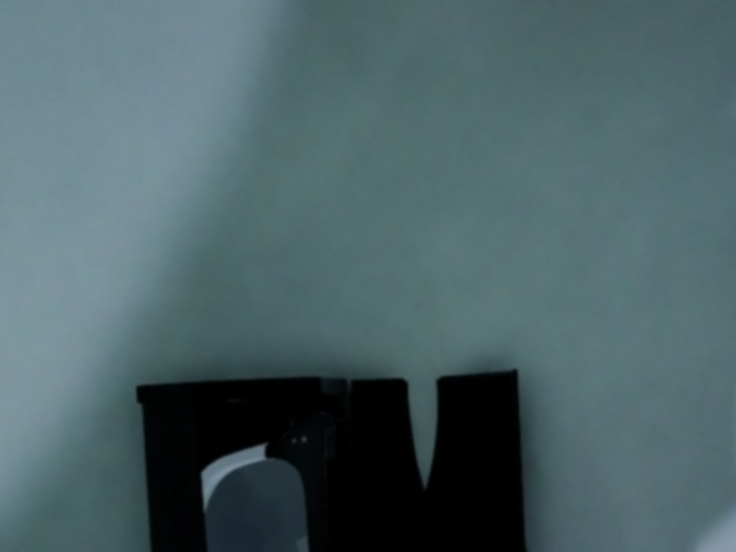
> Please estimate how far the spot at (308, 141) lies from the spot at (93, 167). Measure in centimetres.
6
> Estimate how far from the lens the spot at (201, 120) is. Measure in centimetres.
22
> What's the range from the camera to the spot at (249, 358) (centimetres)?
20
> Say the depth of the spot at (64, 158). Measure in centimetres.
23
> the depth at the spot at (14, 455) (centimetres)?
22
> What is the depth value of the spot at (308, 141) (centimetres)?
21
> Distance of the spot at (440, 173) from the lens (centimetres)?
20
> For this image, determine the depth of the spot at (93, 167). Measure in centimetres.
22
